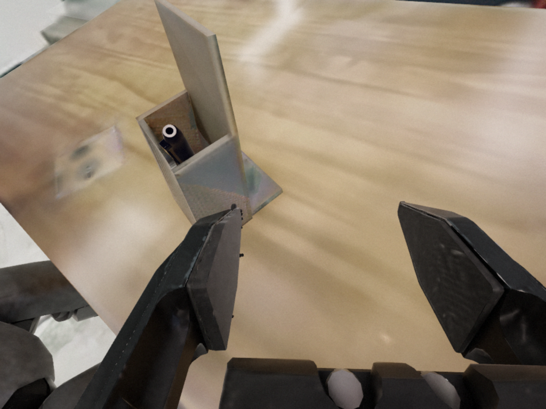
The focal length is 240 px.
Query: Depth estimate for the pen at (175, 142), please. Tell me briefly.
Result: It's roughly 13.6cm from the lens.
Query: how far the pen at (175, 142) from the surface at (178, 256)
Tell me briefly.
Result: It comes to 9.1cm.
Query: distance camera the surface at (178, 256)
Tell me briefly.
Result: I'd estimate 6.4cm.
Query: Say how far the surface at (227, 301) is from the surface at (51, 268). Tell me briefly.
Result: That's roughly 46.4cm.
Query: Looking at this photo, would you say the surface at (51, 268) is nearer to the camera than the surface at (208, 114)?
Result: No.
